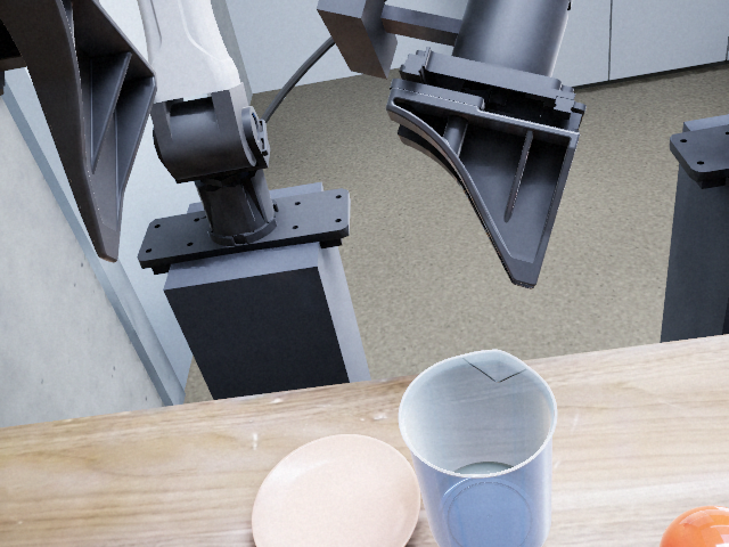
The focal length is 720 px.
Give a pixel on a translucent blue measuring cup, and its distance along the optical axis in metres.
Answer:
(474,499), 0.337 metres

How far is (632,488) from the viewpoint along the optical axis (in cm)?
40.9

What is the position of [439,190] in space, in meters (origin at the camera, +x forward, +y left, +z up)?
(2.272, -0.235, 0.260)

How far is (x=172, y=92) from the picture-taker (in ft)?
1.848

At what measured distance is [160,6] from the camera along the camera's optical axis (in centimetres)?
54.2

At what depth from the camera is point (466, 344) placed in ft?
5.681

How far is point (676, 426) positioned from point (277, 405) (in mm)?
259

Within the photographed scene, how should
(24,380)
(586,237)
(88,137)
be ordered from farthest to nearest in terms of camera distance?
(586,237), (24,380), (88,137)

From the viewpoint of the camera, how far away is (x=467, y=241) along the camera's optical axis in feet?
6.712

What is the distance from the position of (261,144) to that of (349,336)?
246mm

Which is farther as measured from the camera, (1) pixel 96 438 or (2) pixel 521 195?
(1) pixel 96 438

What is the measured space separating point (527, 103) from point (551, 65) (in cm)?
3.3

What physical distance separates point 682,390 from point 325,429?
0.231m

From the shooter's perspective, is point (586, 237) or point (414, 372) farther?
point (586, 237)

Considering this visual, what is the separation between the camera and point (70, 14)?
0.770 ft

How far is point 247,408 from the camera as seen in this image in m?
0.509

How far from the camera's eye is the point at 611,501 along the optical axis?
40.5 centimetres

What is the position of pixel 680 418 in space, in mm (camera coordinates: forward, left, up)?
(439, -192, -88)
